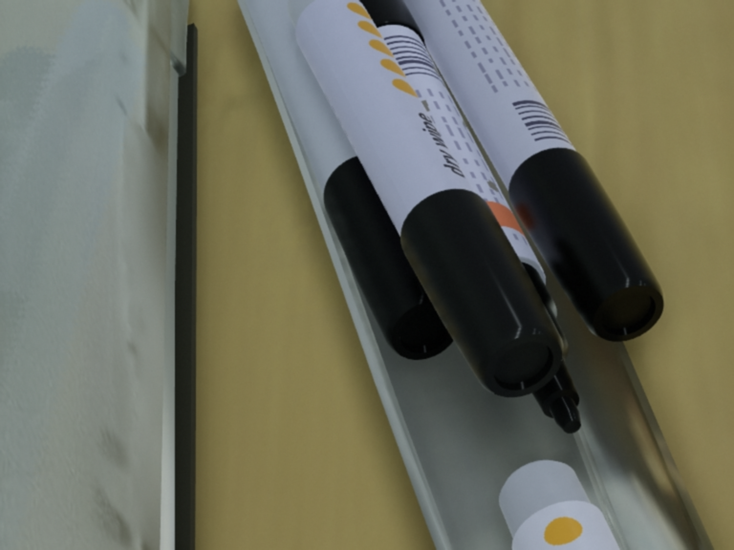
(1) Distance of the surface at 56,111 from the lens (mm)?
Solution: about 357 millimetres
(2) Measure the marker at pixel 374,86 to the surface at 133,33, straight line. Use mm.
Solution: about 70 millimetres
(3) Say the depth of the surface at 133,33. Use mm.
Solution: about 418 millimetres
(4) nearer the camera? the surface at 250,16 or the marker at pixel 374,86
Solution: the marker at pixel 374,86
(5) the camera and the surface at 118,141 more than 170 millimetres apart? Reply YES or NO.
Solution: YES
